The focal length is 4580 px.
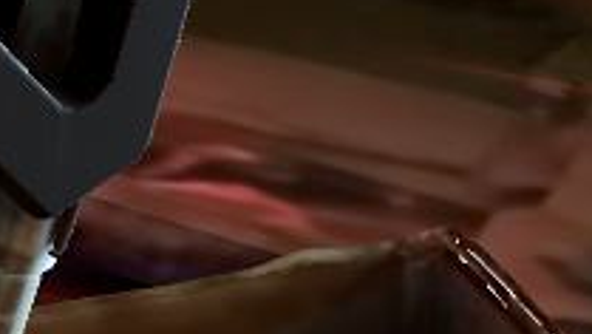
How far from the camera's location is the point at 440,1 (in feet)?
3.04

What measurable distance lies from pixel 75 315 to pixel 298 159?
346mm

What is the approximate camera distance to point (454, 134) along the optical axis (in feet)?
2.87

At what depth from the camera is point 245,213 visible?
86.1cm

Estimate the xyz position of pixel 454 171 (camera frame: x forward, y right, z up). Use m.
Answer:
(0.866, 0.030, -0.001)

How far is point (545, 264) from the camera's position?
0.85 m

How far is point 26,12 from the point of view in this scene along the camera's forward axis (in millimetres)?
463

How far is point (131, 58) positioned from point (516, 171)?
16.26 inches

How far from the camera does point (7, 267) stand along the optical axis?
0.47 m

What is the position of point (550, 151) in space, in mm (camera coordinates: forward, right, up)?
(869, 48, 3)

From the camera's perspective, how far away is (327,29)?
912mm

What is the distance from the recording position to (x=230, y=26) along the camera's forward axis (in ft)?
3.00

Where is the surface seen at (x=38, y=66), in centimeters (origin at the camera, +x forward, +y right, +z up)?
(46.2, -2.6, 1.0)

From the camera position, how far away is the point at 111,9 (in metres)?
0.45
